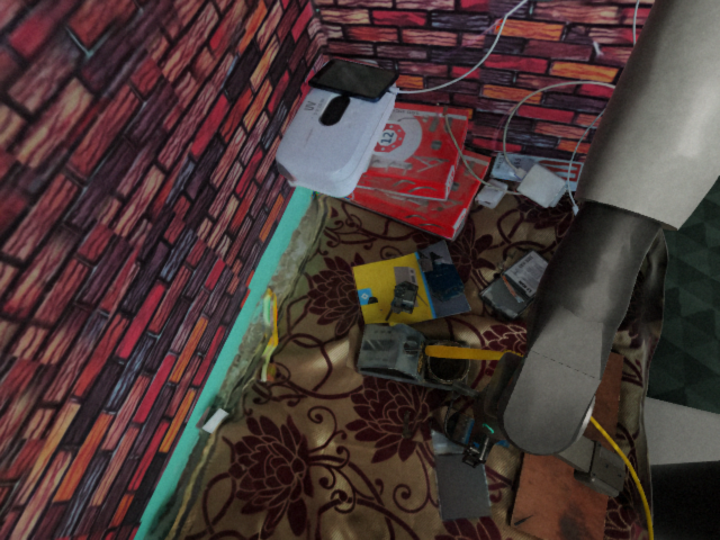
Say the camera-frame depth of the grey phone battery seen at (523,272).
28.1 in
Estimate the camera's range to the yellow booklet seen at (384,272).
29.7 in
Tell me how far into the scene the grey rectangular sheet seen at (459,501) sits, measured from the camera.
22.8 in
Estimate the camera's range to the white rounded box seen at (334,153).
26.4 in
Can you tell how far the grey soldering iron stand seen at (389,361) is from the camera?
23.9 in
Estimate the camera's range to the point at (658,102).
10.7 in
